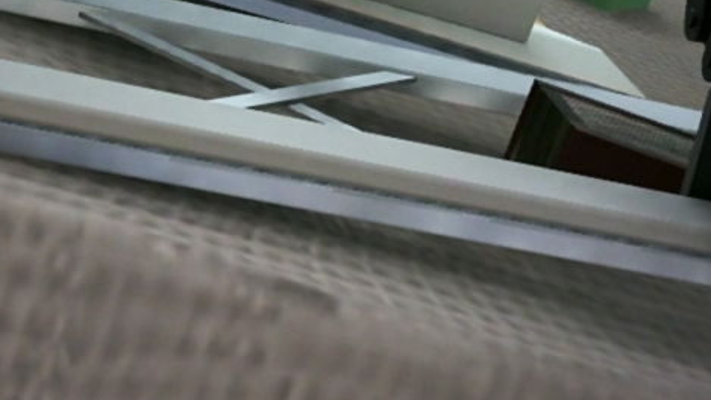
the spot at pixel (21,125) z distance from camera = 0.557 m
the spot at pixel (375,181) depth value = 0.582 m
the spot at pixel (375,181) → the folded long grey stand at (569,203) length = 0.051 m
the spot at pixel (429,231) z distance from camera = 0.589 m
